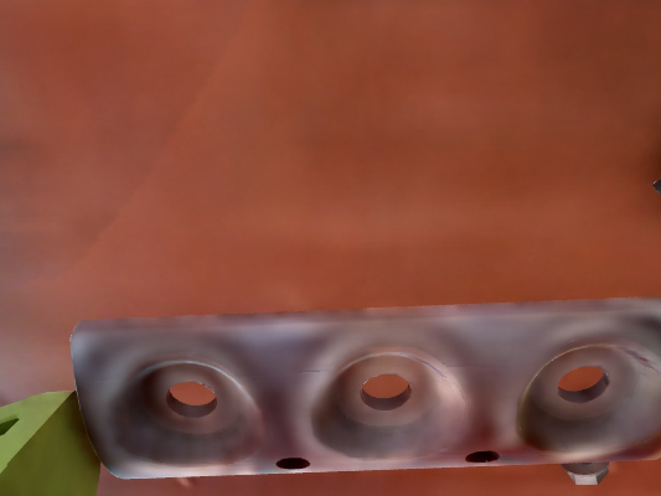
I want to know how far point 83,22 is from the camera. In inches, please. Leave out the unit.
4.6

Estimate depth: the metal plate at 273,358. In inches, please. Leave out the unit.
3.3

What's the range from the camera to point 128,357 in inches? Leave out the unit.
3.3

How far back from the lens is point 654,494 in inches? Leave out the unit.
7.6

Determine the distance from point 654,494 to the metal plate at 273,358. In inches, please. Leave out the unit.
6.2

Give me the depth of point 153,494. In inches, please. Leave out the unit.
7.5

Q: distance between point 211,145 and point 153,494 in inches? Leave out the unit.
4.4

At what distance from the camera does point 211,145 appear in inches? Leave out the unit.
5.2

